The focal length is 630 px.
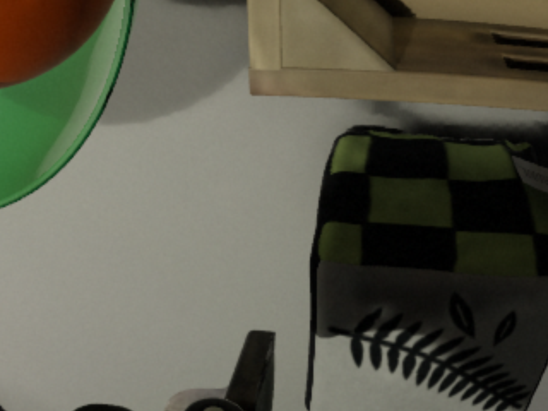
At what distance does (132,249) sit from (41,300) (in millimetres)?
70

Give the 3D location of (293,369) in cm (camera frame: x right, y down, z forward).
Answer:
(1.0, 8.3, 31.2)

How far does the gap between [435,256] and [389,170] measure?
43 millimetres

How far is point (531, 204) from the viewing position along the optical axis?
7.15 inches

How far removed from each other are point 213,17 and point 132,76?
40 millimetres

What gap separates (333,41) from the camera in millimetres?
158

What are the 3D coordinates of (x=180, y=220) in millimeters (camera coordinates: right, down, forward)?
(-40, 6, 266)

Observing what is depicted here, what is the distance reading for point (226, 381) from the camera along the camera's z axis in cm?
32.5

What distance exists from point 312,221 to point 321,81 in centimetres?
10.1

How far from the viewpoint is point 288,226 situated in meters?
0.261

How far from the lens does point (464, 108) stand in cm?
22.0

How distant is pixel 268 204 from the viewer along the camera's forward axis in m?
0.256

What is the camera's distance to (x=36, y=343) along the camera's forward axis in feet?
1.085

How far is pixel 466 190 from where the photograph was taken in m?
0.190
